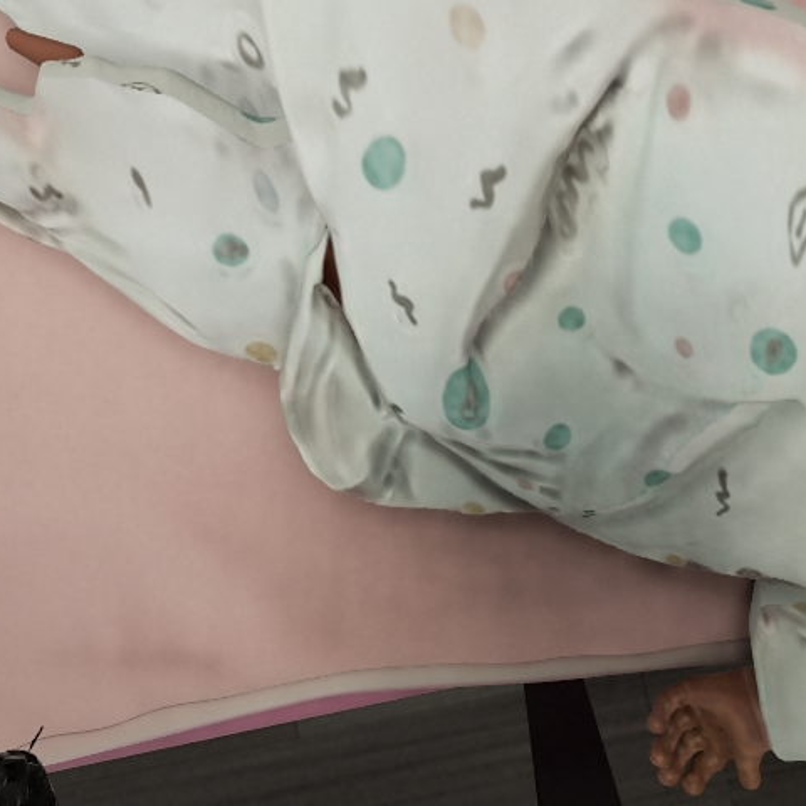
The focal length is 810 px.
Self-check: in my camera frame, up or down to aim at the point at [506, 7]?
Up

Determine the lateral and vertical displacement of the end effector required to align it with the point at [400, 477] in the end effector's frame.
Left 2 centimeters, down 5 centimeters

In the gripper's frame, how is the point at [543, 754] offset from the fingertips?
Right 5 centimeters, down 29 centimeters, forward 33 centimeters

